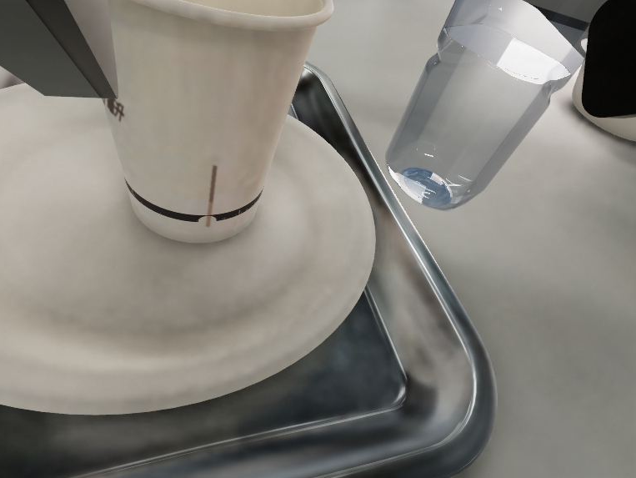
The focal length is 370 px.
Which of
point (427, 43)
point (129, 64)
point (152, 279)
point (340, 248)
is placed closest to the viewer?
point (129, 64)

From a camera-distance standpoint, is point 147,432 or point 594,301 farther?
point 594,301

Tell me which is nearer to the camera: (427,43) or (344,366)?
(344,366)

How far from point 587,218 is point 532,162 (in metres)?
0.058

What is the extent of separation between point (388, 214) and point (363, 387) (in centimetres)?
7.6

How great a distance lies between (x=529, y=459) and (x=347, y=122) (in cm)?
17.8

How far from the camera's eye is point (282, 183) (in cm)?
18.9

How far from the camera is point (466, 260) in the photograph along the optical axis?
194 mm

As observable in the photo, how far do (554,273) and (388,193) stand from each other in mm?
108

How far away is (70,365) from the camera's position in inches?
3.72

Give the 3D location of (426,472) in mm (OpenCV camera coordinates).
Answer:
(30, 65, 102)

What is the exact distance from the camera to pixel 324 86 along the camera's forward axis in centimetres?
23.6

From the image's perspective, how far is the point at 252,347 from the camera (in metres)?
0.110

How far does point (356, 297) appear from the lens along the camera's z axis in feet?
0.445

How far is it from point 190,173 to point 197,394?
66 mm

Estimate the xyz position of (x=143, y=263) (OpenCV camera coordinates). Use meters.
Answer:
(-0.064, 0.009, 0.136)

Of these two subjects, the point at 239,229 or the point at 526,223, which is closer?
the point at 239,229

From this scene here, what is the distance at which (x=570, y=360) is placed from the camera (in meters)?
0.168

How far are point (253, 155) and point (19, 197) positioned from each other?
9.5 cm

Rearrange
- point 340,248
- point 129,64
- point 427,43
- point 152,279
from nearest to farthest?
point 129,64 → point 152,279 → point 340,248 → point 427,43

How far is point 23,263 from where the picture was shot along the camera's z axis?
0.124 m

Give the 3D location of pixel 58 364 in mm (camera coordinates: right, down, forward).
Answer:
(-66, 32, 94)

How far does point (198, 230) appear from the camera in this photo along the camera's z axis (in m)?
0.141
